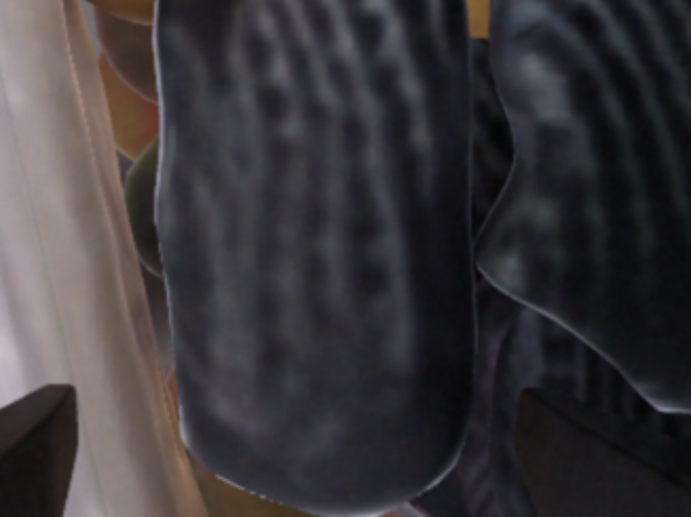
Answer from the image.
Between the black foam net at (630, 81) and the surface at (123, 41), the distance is 18.4 cm.
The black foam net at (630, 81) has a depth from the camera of 11.3 cm.
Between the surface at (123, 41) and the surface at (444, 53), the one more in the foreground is the surface at (444, 53).
